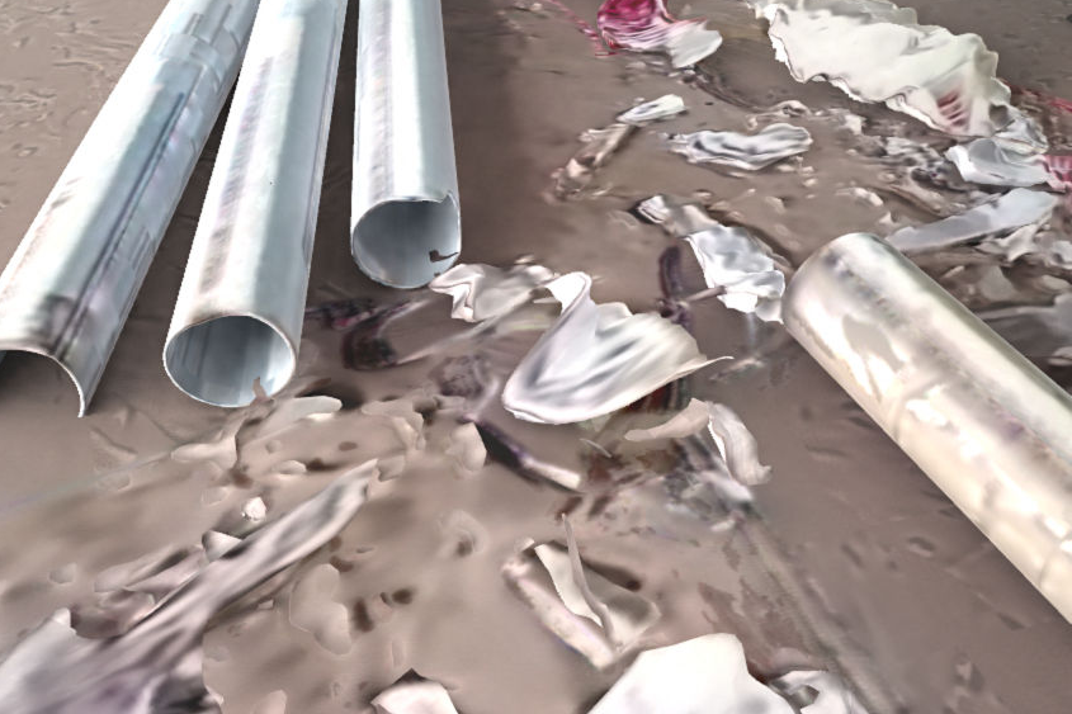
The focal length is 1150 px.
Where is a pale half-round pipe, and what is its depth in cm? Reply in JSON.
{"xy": [95, 209], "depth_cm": 90.8}
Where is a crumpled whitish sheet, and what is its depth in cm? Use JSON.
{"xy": [822, 29], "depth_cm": 116.8}
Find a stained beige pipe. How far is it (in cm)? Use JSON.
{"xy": [1015, 491], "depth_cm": 66.5}
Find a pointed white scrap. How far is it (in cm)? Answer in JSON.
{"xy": [601, 344], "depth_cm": 84.1}
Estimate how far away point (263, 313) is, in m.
0.780
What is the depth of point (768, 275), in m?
0.889
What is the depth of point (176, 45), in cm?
111.7
